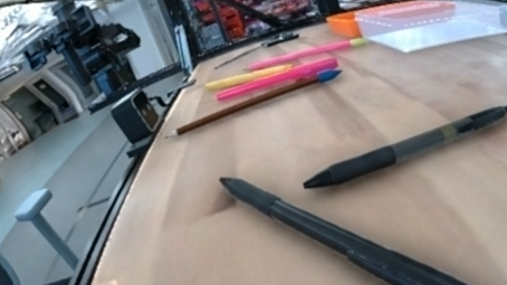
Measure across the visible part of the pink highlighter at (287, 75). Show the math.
True span: about 13.8 cm
Opposite edges: (216, 95), (338, 62)
Span in pixels = sqrt((338 - 216)^2 + (95 - 62)^2) = 126 px
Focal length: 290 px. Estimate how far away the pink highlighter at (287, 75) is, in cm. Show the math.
Depth = focal length * true span / span in pixels = 290 * 13.8 / 126 = 31.8 cm
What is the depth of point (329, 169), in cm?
13.3
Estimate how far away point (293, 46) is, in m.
0.467
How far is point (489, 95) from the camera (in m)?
0.159
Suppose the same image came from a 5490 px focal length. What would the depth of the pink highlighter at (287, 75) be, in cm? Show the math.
Depth = focal length * true span / span in pixels = 5490 * 13.8 / 126 = 601.3 cm
